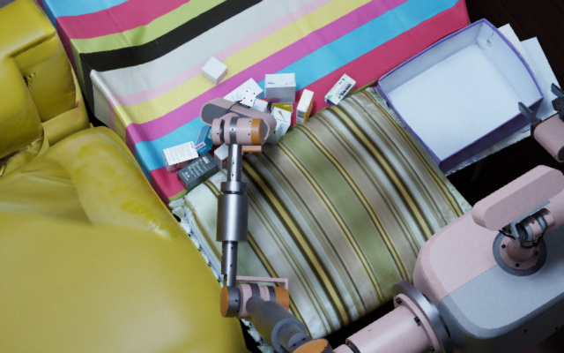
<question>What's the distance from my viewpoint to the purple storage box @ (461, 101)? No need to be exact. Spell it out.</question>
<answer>Three hundred thirty-four centimetres.</answer>
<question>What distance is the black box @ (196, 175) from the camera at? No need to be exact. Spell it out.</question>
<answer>Three hundred eleven centimetres.</answer>
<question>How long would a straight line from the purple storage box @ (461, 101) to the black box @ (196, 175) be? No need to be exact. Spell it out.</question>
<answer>Sixty-six centimetres.</answer>
